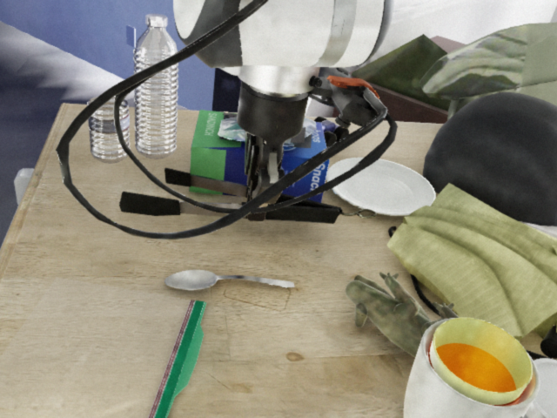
pixel (469, 49) / pixel (411, 64) distance (centimeters)	53.4
pixel (550, 246) / pixel (274, 379) distance (centimeters)	40.5
pixel (202, 43) / pixel (33, 245) distance (centimeters)	40.7
farther from lens, pixel (202, 43) or pixel (411, 64)	pixel (411, 64)
pixel (550, 246) range from camera (centimeters)	70.3
pixel (33, 245) depth estimate (centimeters)	65.8
distance camera to pixel (274, 379) (centimeters)	53.7
pixel (469, 49) rearward offset from pixel (231, 0) (centimeters)	68.7
